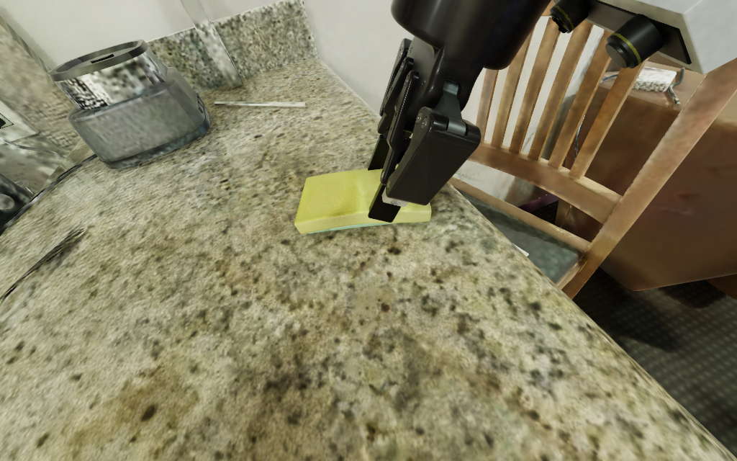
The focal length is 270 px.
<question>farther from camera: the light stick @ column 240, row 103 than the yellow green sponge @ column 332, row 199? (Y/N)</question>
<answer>Y</answer>
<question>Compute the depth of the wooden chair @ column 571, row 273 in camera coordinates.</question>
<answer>555 mm</answer>
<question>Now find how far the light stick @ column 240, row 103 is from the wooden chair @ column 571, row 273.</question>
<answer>716 mm</answer>
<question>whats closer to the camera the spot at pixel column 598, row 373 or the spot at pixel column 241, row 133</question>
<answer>the spot at pixel column 598, row 373</answer>
